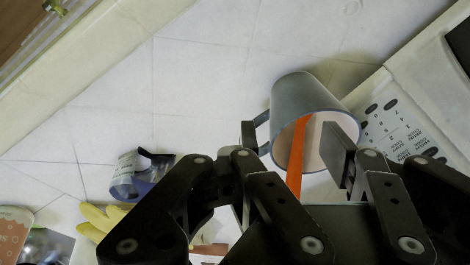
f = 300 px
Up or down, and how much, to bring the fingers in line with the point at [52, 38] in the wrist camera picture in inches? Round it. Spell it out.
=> up: one inch
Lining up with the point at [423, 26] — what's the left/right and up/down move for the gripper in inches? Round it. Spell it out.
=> right: eight inches, up: two inches
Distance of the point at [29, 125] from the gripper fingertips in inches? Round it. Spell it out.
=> fourteen inches
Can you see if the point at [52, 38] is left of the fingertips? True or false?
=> true
